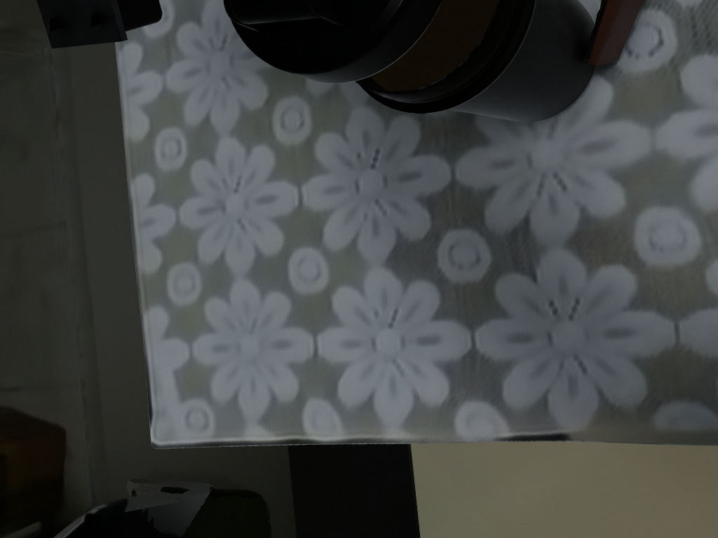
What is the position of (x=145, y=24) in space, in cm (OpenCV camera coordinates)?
(-5.5, -6.3, 21.3)

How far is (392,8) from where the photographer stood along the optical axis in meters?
0.273

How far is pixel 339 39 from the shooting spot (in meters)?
0.281

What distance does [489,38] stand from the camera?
298 mm

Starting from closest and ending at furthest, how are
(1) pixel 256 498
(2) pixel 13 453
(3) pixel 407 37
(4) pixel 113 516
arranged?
(3) pixel 407 37, (4) pixel 113 516, (1) pixel 256 498, (2) pixel 13 453

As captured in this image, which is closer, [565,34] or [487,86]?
[487,86]

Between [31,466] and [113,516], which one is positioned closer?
[113,516]

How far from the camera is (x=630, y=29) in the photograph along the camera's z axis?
389 mm

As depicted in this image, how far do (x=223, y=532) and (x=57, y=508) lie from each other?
481mm

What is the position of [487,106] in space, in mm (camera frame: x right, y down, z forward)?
(56, -70, 356)

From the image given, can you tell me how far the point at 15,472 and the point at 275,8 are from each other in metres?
1.370

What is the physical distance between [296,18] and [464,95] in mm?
80

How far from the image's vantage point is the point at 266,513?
124.7cm

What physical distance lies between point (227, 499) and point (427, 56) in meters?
0.949

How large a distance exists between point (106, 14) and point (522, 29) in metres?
0.164

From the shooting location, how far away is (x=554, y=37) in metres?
0.344

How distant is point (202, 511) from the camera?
117.4 cm

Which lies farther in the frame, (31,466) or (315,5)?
(31,466)

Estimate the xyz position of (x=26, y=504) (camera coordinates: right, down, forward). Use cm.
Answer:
(-58.9, 41.9, 146.0)

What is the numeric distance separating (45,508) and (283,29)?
1.414 m

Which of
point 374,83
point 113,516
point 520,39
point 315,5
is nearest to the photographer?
point 315,5

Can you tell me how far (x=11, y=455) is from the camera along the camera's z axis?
4.673 ft

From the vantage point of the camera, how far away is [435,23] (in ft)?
1.321
